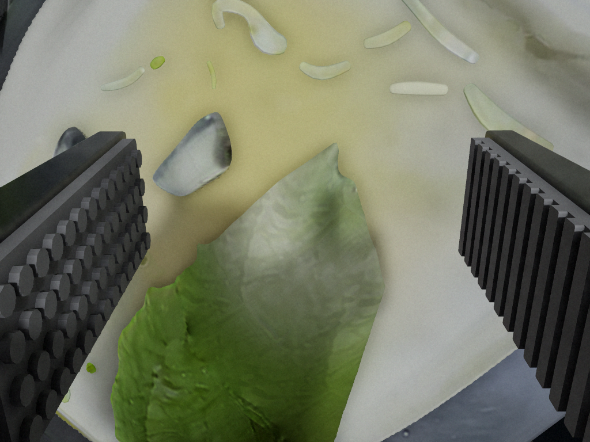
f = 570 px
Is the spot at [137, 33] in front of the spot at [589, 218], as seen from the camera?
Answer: no
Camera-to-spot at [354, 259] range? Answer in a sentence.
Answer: The distance from the camera to the spot at [354, 259] is 27.0 cm.
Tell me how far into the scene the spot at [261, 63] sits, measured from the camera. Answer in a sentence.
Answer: In camera coordinates, the spot at [261, 63] has a depth of 27.2 cm.
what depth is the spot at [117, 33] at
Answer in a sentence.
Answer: In this image, the depth of the spot at [117, 33] is roughly 28.0 cm.
